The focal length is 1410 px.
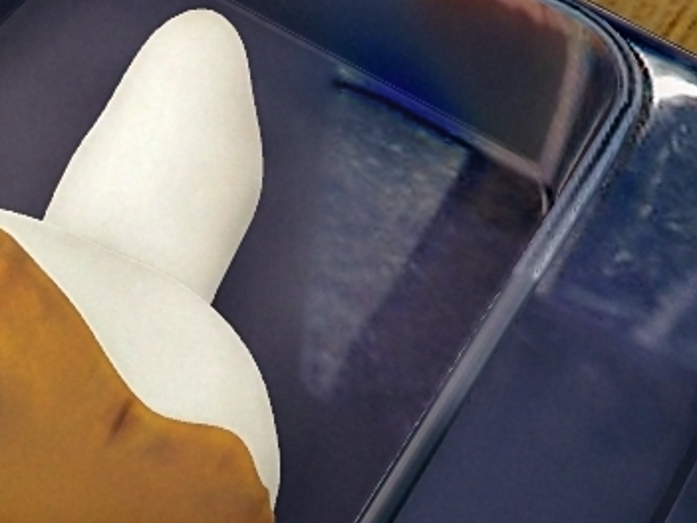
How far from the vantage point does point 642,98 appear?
196 mm

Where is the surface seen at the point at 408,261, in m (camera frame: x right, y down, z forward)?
(0.009, 0.000, 0.213)

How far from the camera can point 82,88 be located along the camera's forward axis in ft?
0.726

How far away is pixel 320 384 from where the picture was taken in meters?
0.201

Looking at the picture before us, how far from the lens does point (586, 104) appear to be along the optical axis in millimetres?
208

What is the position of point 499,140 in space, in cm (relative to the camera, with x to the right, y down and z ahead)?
(2.4, -2.0, 22.7)

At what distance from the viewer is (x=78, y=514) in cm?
14.8

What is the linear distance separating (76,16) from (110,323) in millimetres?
88

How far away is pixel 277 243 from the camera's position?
21.2 centimetres

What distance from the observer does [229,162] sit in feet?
0.617

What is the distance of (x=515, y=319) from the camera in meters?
0.174

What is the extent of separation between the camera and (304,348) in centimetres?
20.3

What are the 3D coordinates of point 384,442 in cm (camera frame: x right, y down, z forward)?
(0.5, 2.5, 19.8)

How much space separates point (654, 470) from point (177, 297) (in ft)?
0.195

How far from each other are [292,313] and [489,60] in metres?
0.049
